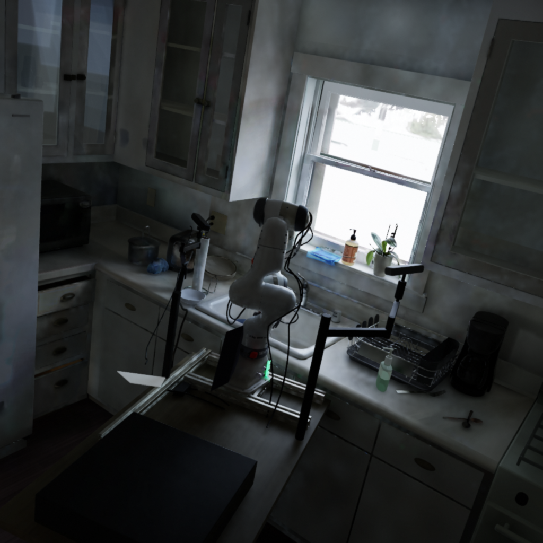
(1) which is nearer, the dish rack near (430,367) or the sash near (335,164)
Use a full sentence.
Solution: Looking at the dish rack near (430,367) and the sash near (335,164), what sits nearer the lens is the dish rack.
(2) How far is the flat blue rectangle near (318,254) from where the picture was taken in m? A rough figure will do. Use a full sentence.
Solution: The flat blue rectangle near (318,254) lies at roughly 2.9 metres from the camera.
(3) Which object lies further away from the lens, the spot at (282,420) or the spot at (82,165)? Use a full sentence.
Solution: Of the spot at (282,420) and the spot at (82,165), the more remote from the camera is the spot at (82,165).
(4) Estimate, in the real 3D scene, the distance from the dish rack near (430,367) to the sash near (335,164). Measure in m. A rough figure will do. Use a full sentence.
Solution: From the dish rack near (430,367) to the sash near (335,164) it is 1.2 metres.
